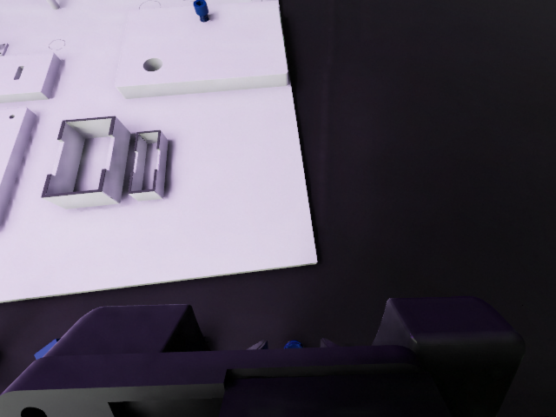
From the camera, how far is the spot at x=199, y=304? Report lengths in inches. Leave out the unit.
7.2
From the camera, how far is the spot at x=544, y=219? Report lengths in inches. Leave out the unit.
7.3
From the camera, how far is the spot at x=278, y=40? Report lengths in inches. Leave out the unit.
9.8
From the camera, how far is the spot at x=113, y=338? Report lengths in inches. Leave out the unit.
1.8
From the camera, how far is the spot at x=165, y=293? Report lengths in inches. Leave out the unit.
7.3
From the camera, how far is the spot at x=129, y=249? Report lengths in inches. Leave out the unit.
7.6
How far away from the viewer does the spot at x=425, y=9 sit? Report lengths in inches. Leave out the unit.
11.3
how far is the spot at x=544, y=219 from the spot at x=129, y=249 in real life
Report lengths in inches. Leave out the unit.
12.3
